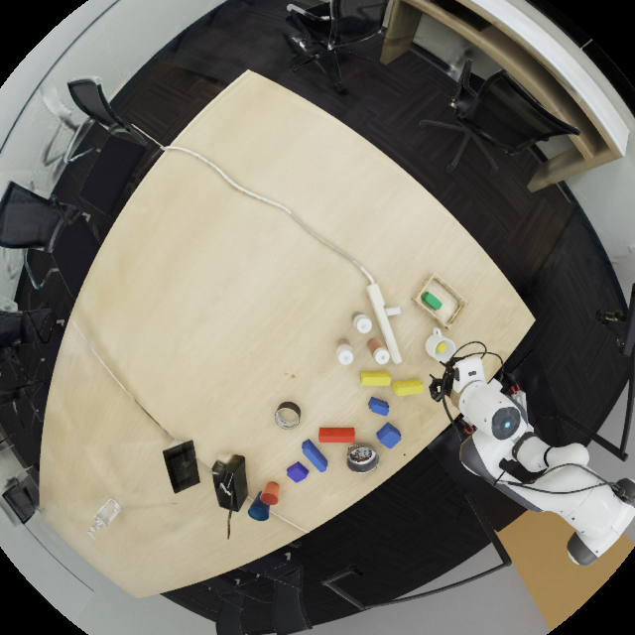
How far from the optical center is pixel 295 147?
796 mm

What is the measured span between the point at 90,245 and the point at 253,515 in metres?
1.675

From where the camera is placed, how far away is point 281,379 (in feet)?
2.956

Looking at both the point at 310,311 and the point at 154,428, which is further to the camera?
the point at 154,428

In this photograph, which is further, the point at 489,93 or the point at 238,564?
the point at 238,564

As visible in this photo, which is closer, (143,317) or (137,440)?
(143,317)

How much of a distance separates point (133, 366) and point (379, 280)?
1017 millimetres

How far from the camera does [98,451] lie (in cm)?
101.4

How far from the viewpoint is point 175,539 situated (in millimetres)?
1076

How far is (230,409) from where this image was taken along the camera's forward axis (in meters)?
0.925

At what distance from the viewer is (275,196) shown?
82.3cm

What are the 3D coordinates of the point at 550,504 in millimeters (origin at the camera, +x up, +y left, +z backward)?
(-357, -444, -286)

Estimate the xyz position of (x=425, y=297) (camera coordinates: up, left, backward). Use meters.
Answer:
(0.065, -0.344, -0.814)

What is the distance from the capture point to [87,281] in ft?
2.918

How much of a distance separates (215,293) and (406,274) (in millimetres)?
638

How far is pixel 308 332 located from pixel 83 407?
1263 mm

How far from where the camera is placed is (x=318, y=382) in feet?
2.942

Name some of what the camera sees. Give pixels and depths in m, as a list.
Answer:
- chair (355,23): 0.810 m
- white power strip (377,298): 0.802 m
- small clear container (108,508): 0.989 m
- black box (223,476): 0.940 m
